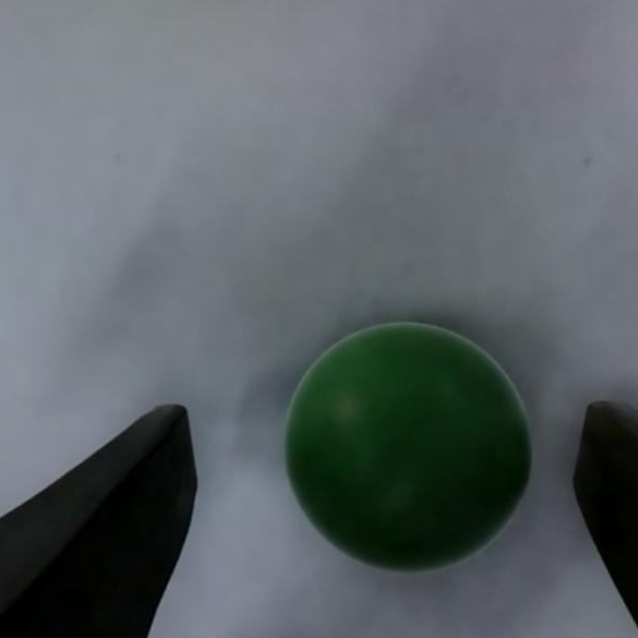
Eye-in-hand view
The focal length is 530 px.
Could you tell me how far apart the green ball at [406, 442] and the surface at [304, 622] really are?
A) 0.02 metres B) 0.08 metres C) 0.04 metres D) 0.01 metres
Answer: B
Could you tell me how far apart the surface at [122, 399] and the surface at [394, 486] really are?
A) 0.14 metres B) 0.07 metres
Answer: B
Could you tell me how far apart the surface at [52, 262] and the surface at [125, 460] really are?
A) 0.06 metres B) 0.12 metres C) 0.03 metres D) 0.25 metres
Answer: A
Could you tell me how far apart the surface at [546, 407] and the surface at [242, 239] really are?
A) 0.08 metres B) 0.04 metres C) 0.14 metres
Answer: A
